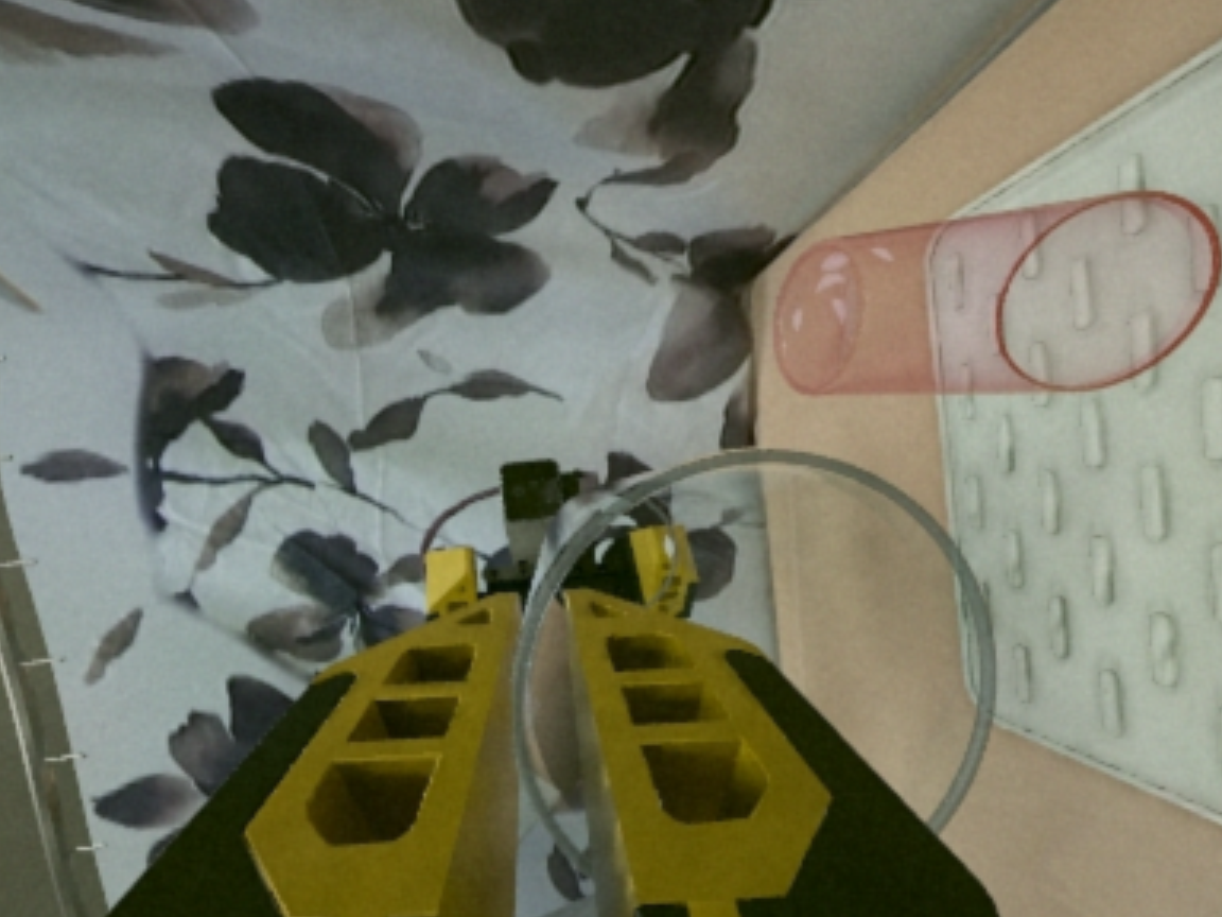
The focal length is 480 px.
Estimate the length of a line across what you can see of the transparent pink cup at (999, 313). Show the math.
Physical span ≈ 7.8 cm
Endpoints: (984, 213), (1012, 394)
Span in the image = √((1012 - 984)² + (394 - 213)²) = 183 px
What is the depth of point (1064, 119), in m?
0.232
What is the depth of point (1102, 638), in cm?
24.0
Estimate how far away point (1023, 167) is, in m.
0.252
